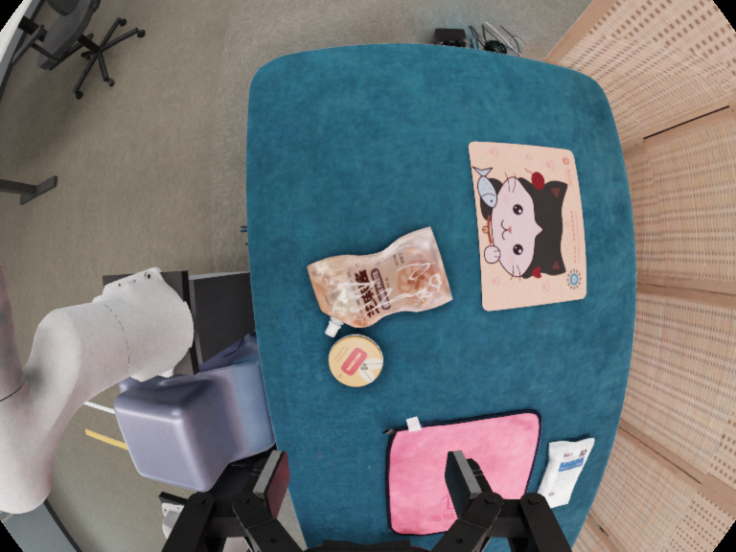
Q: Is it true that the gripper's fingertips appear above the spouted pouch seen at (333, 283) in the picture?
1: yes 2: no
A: 2
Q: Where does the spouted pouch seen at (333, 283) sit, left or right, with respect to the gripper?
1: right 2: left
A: 2
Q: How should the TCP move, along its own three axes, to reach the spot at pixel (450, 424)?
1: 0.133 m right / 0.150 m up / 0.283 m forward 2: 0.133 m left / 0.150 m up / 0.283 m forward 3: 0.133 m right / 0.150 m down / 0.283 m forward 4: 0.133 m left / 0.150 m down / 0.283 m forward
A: 3
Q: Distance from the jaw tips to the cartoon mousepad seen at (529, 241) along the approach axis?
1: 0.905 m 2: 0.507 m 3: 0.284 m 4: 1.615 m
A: 3
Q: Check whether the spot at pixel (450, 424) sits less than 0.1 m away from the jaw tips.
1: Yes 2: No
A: 2
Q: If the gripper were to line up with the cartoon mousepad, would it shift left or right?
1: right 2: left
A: 1
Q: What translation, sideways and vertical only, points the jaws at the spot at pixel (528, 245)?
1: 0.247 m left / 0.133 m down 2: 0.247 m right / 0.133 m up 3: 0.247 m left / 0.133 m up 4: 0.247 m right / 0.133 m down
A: 2
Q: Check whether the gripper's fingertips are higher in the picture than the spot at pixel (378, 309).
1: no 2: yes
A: 1
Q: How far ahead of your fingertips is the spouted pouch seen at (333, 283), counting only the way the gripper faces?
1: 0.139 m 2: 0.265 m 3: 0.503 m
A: 2
